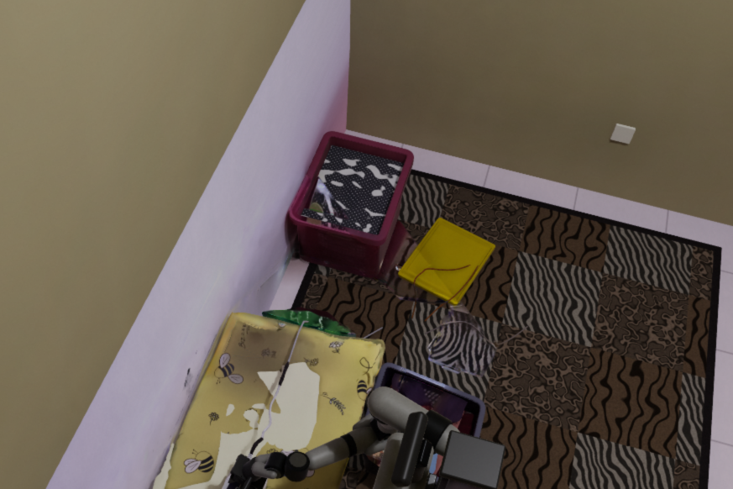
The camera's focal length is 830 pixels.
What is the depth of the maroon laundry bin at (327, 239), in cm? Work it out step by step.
Physical size: about 57.1 cm
Edges: (329, 267), (364, 138)
Size in pixels = sqrt((364 - 329)^2 + (267 - 138)^2) = 134 px
Depth = focal length * physical size / size in pixels = 830 * 57.1 / 134 = 353.7 cm
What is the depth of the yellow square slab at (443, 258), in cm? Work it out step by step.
Physical size: about 29.4 cm
Edges: (419, 242), (474, 279)
Size in pixels = sqrt((474 - 419)^2 + (279 - 242)^2) = 66 px
Depth = focal length * physical size / size in pixels = 830 * 29.4 / 66 = 369.7 cm
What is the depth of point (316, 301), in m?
3.457
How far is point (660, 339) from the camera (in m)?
3.463
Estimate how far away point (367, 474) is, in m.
3.053
